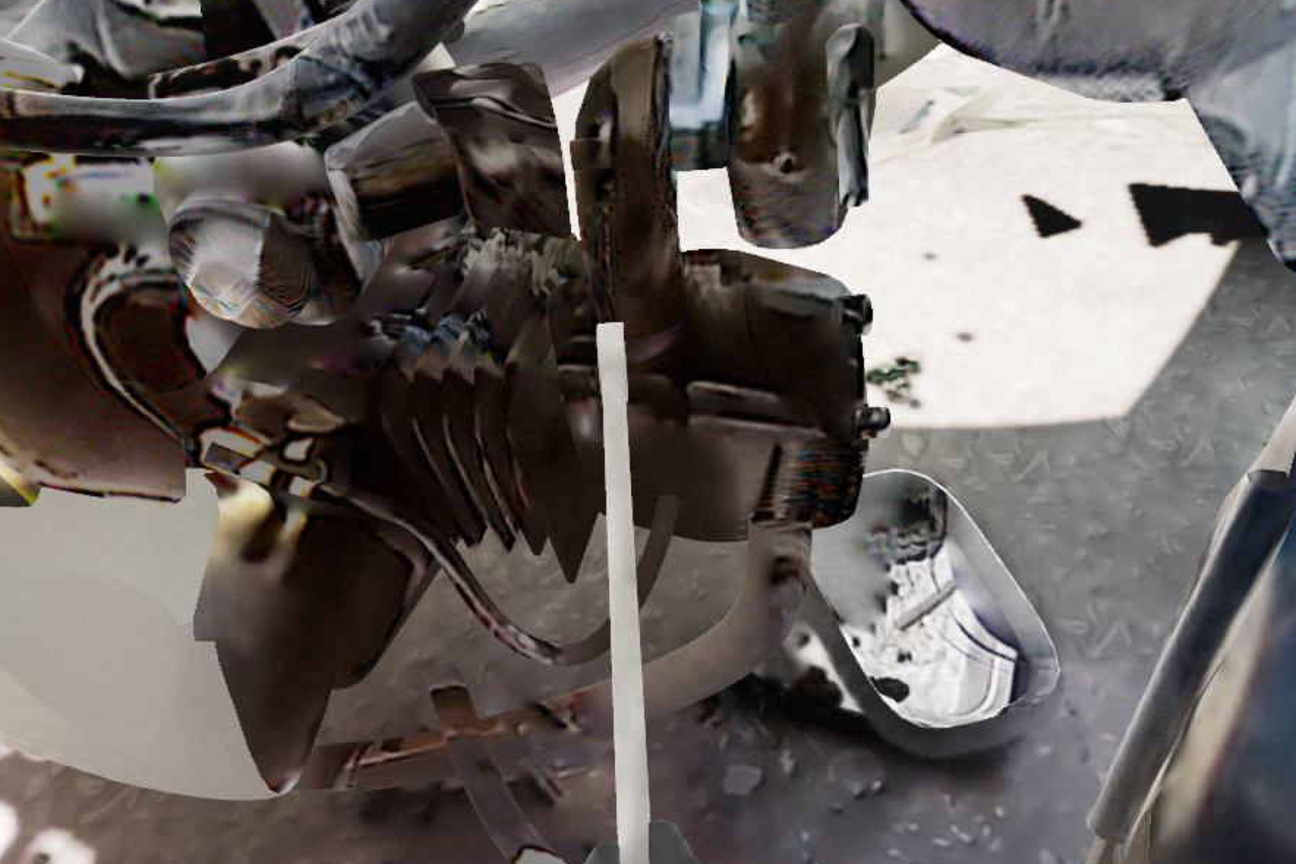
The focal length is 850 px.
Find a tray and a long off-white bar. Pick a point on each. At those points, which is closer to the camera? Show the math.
Tray: pixel (929, 589), depth ~ 65.9 cm
Long off-white bar: pixel (621, 530), depth ~ 13.5 cm
Comparison: 13.5 < 65.9
Closer: long off-white bar
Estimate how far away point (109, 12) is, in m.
0.219
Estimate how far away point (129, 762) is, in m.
0.279
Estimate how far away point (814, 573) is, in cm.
65.0
